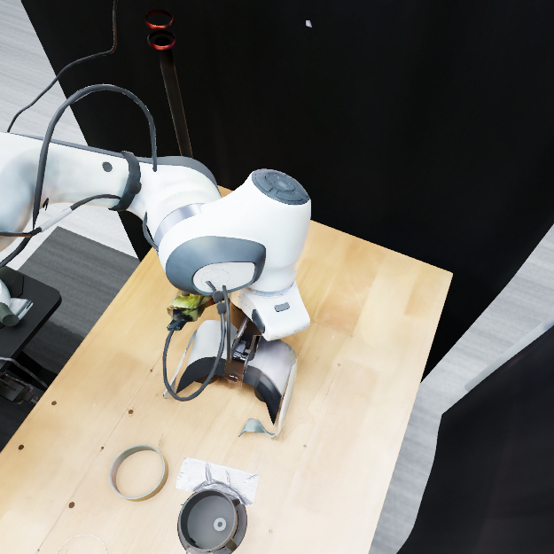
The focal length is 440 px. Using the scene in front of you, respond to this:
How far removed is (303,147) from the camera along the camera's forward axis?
901 millimetres

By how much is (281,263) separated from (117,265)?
5.188 feet

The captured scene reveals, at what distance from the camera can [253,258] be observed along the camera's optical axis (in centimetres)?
48.9

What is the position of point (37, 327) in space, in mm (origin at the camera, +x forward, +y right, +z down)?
(862, -448, 104)

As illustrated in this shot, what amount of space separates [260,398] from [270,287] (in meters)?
0.278

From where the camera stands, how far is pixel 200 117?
0.961 meters

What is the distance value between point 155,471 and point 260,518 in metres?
0.183

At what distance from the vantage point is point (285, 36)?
745 mm

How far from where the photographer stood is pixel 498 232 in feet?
2.906

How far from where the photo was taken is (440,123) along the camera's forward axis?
735 mm

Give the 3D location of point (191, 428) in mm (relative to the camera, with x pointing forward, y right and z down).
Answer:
(732, -139, 260)

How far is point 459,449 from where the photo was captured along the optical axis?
4.158ft

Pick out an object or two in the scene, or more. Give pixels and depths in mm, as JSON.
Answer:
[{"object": "white curved shell", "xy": [277, 355], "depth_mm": 717}, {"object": "dark taped holder", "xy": [217, 547], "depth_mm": 578}]

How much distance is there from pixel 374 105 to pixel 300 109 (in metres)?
0.140

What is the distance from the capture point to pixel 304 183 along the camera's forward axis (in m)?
0.979
